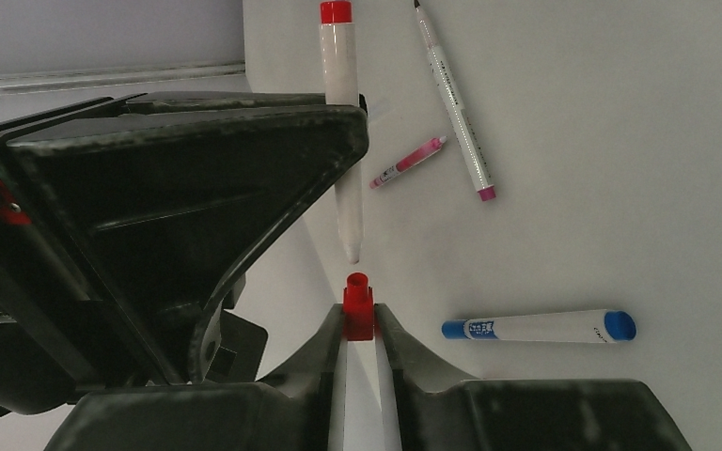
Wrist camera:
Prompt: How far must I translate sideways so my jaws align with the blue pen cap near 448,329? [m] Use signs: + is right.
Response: 0.077

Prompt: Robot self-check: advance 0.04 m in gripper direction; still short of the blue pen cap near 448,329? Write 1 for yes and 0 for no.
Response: 1

